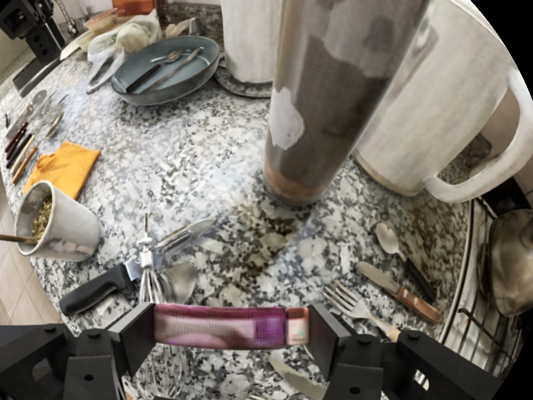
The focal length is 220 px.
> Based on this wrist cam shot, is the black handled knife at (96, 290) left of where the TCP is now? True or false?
true
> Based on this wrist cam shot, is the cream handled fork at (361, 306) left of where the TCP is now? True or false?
false
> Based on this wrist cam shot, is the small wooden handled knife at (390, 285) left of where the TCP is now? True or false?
false
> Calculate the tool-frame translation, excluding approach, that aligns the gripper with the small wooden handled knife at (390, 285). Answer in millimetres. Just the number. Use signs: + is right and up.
171, -21
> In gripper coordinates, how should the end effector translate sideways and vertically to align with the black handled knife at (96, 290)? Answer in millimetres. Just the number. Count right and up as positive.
-145, -23
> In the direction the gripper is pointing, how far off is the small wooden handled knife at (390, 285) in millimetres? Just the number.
89
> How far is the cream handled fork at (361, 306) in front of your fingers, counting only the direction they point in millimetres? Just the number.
85
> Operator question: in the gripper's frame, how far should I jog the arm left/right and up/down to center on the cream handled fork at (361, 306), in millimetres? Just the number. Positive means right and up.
130, -38
